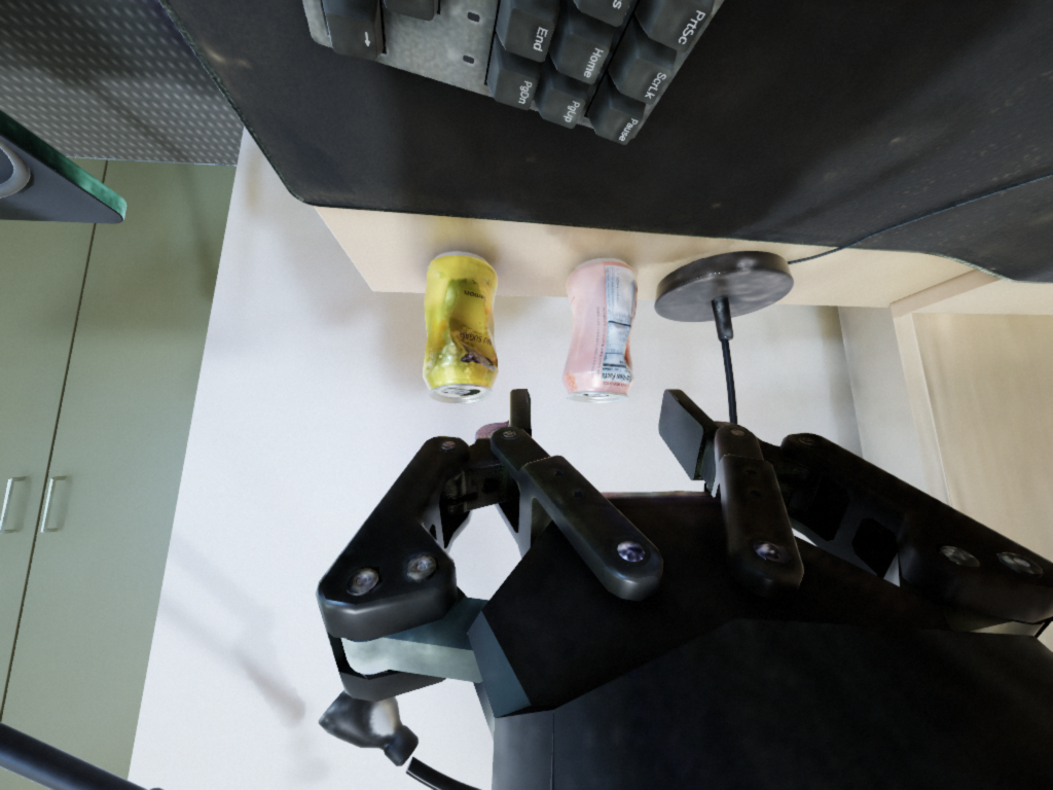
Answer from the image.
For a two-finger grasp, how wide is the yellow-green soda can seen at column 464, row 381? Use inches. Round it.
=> It measures about 2 inches.
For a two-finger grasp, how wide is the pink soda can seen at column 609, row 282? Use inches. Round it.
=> It measures about 2 inches.
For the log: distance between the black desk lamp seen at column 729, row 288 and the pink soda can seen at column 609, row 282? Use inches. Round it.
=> About 5 inches.
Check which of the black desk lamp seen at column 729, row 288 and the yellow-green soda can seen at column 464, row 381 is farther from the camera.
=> Looks like the black desk lamp.
